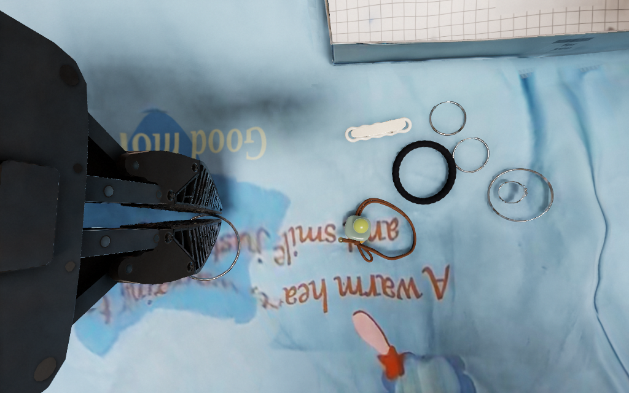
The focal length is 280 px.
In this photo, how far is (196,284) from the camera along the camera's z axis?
23.5cm

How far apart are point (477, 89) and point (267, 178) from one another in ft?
0.650

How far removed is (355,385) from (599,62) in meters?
0.332

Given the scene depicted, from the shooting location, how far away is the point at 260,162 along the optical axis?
9.86 inches

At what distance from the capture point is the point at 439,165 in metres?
0.252

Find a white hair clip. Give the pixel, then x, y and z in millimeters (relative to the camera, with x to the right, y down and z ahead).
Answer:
[376,132], at (53, -55, 244)

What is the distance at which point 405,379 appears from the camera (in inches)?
8.67

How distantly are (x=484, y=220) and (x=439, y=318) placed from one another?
0.094 metres

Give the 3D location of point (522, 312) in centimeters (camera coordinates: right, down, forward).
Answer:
(16.2, 9.0, 22.1)

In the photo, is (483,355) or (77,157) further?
(483,355)

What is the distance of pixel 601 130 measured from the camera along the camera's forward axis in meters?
0.224

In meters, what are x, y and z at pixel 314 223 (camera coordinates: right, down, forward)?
(0.000, 0.024, 0.245)

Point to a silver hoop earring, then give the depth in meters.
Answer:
(201,215), 0.197 meters

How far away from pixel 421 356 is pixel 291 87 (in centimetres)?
24.9

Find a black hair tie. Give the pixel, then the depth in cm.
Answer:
[395,180], 24.4 cm

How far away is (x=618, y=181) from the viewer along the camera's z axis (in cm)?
23.0

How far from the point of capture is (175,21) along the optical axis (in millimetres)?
229

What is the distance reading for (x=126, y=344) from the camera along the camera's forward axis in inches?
8.97

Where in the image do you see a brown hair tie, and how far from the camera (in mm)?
(356,233), 227 mm

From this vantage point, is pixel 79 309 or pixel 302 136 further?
pixel 302 136
